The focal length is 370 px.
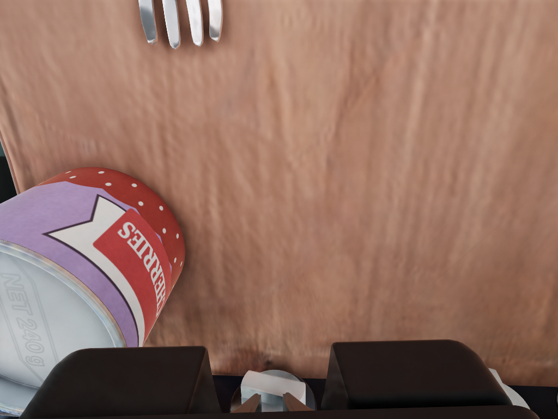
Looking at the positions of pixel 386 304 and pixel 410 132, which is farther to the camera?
pixel 386 304

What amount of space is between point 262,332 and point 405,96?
0.380 ft

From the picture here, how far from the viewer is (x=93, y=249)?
10.3 cm

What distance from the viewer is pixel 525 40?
113 millimetres

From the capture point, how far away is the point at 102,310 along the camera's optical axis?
95mm

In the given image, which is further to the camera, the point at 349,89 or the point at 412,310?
the point at 412,310

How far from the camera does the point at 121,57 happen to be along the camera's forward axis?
123mm

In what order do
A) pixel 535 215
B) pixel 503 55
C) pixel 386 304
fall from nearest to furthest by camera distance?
pixel 503 55, pixel 535 215, pixel 386 304

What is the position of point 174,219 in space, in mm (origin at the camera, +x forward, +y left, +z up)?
(145, 41, -4)

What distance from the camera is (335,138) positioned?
5.10 inches

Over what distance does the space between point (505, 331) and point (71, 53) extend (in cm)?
20.1

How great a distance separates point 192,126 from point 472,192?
10.4cm

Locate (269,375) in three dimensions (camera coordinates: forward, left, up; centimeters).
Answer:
(16.3, 0.4, -7.3)

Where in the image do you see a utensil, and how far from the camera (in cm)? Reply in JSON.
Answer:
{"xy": [171, 22], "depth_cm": 11.4}

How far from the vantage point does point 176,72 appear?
0.124 meters

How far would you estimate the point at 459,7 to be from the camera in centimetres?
11.0

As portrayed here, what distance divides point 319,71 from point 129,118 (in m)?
0.069

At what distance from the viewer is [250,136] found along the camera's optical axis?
5.17 inches
